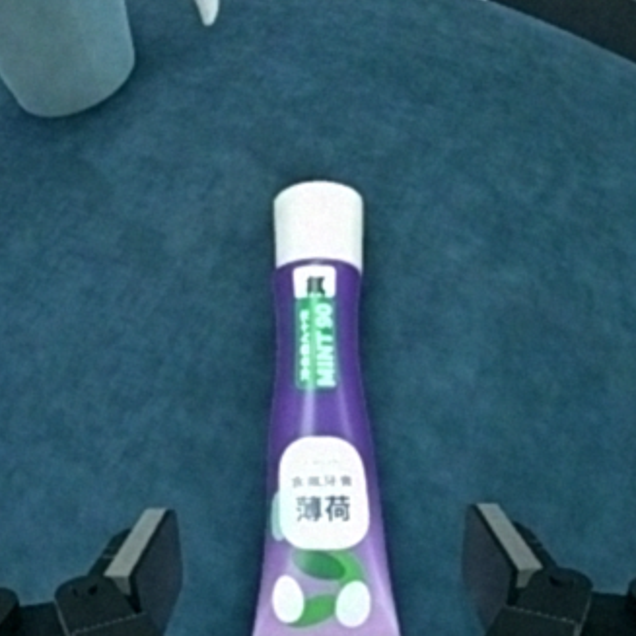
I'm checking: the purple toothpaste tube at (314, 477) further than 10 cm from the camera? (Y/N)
Y
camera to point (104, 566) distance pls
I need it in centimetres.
11.6 cm
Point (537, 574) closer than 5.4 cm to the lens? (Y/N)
N
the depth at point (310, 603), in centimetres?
17.9 cm
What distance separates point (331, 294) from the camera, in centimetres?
20.5 cm
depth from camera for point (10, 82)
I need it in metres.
0.265 m
